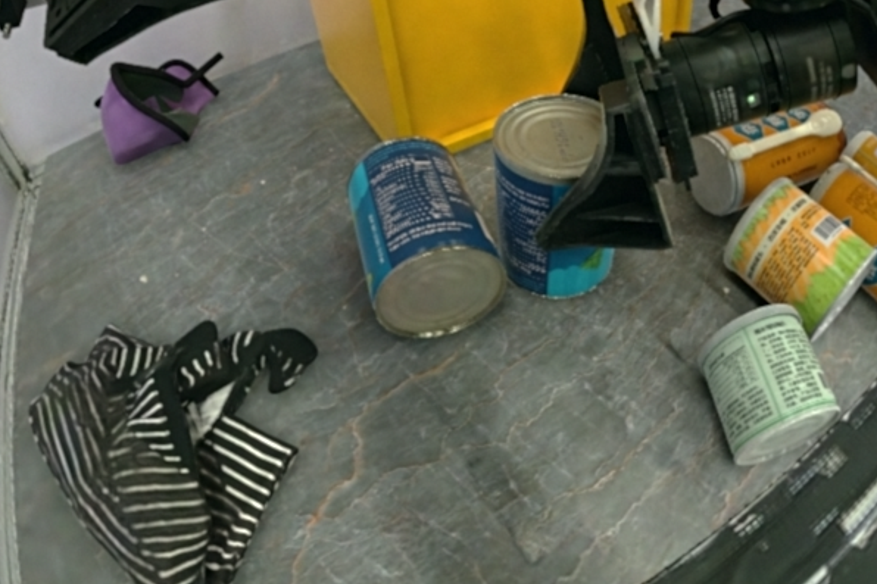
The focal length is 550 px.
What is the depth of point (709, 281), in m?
0.354
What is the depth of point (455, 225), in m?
0.318
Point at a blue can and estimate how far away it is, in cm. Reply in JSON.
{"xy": [424, 234], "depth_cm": 31.2}
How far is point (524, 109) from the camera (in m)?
0.345
